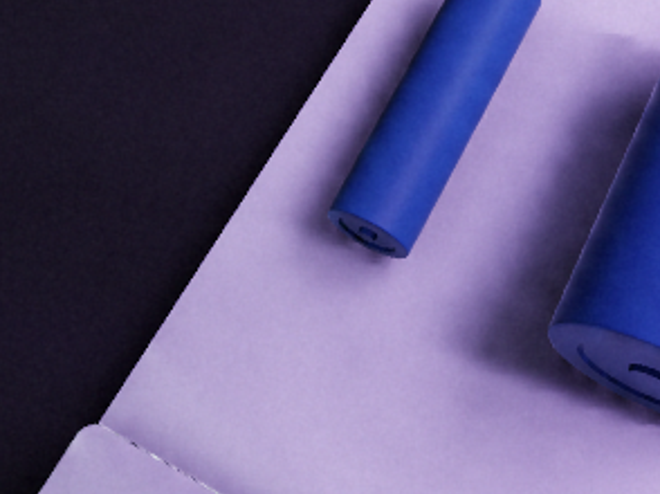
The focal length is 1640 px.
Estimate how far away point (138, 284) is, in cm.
26.9
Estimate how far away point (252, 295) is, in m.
0.261
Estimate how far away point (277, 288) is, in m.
0.262
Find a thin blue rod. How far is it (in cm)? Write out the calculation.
Pixel: (450, 57)
Edge pixels: (397, 85), (475, 128)
Apparent size = sqrt((475 - 397)^2 + (128 - 85)^2) = 89 px
Physical size: about 1.4 cm
Distance = focal length * physical size / apparent size = 1640 * 1.4 / 89 = 25.8 cm
